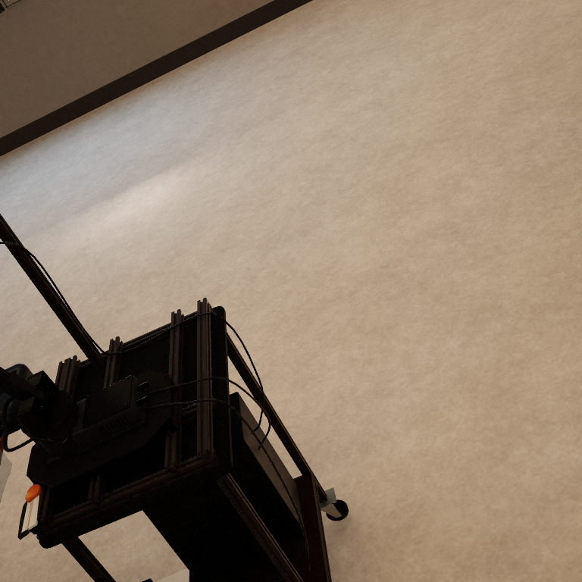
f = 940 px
The distance from the camera to the point at (x=192, y=363) is 1.80 m.
The point at (x=201, y=462) lies at roughly 1.51 m from the camera.
From the camera's viewpoint, the closer of the point at (x=141, y=465) and the point at (x=78, y=361) is the point at (x=141, y=465).
The real-world distance between the point at (x=296, y=492) and the point at (x=227, y=338) is approximately 0.41 m.
The point at (x=69, y=370) lies at roughly 1.91 m from the camera.
